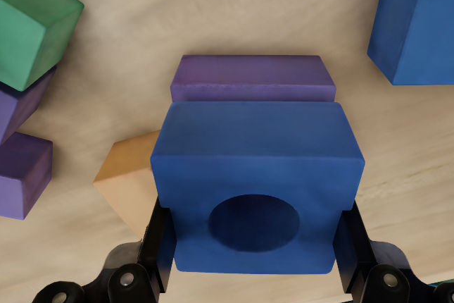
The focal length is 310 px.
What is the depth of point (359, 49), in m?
0.172
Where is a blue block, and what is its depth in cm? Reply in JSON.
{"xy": [243, 198], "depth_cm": 16.7}
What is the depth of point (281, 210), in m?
0.154
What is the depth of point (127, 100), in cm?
19.0
